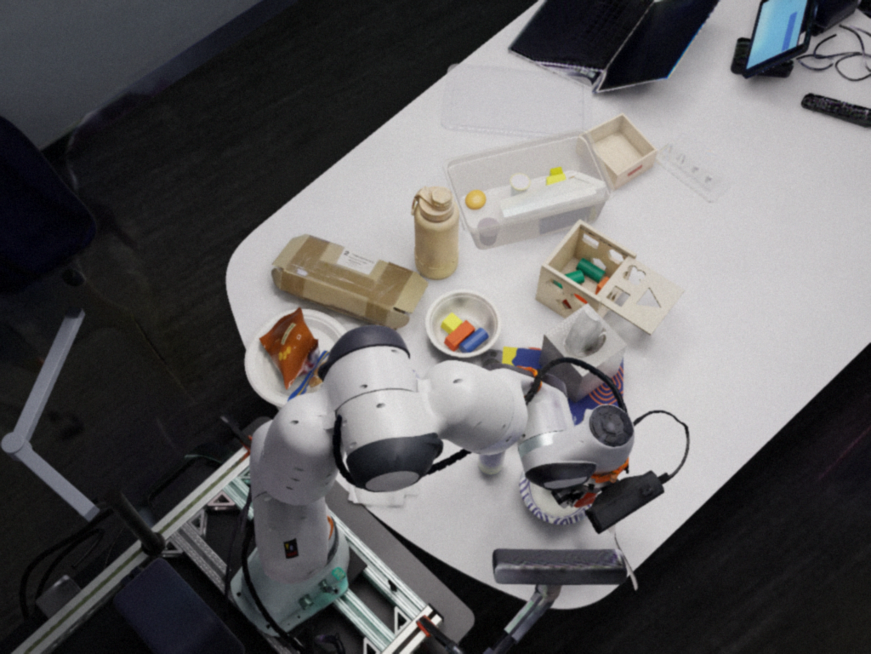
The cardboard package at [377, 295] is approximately 0.13 m in width.
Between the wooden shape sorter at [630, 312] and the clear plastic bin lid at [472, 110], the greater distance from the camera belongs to the clear plastic bin lid.
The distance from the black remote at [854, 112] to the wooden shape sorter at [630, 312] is 0.84 m.
